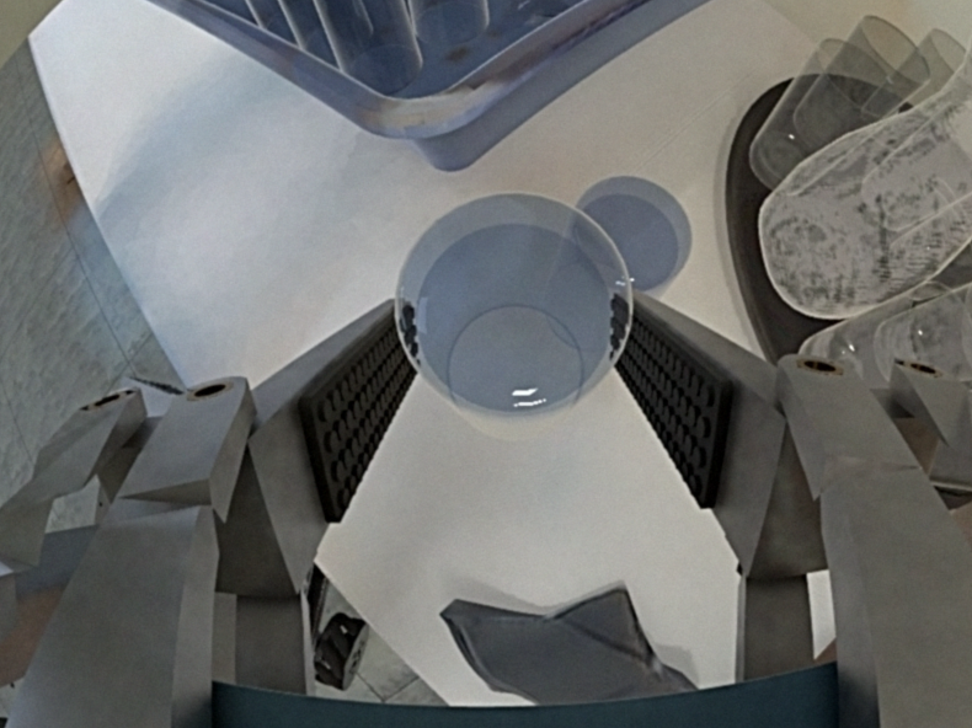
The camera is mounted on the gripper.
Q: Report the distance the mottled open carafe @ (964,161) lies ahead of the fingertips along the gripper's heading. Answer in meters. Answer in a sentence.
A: The forward offset of the mottled open carafe @ (964,161) from the gripper's fingertips along the approach axis is 0.031 metres.
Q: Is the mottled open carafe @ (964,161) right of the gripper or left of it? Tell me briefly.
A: The mottled open carafe @ (964,161) lies to the gripper's right.
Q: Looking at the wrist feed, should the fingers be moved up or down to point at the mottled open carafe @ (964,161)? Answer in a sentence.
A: In the wrist camera image, pointing straight at the mottled open carafe @ (964,161) requires the gripper to move up.
